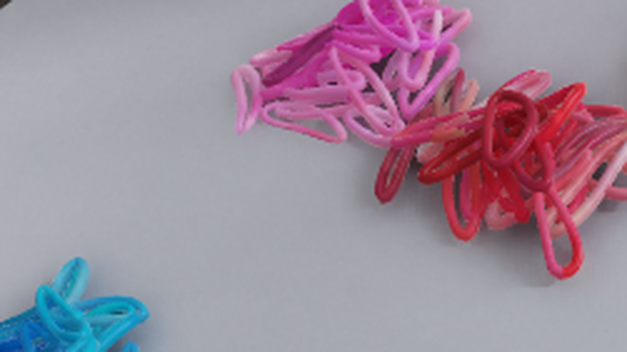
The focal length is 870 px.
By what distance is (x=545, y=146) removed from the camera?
158mm

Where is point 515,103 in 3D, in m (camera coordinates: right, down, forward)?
(0.040, -0.014, 0.172)

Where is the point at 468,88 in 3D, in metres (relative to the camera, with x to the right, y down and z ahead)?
(0.033, -0.019, 0.185)

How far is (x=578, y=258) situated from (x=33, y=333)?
0.11m

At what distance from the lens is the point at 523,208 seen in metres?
0.15

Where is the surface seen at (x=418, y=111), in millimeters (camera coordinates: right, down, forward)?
(23, -14, 188)

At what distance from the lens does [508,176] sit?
0.522 feet

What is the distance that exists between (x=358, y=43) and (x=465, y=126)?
4.1 centimetres

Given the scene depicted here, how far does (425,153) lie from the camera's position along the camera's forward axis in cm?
17.5

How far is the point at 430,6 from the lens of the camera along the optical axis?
0.694 feet

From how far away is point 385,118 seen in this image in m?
0.19

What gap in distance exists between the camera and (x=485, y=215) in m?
0.16

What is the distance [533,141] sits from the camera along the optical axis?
6.21 inches

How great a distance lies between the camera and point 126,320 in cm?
17.3

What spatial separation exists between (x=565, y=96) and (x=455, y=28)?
0.147 ft
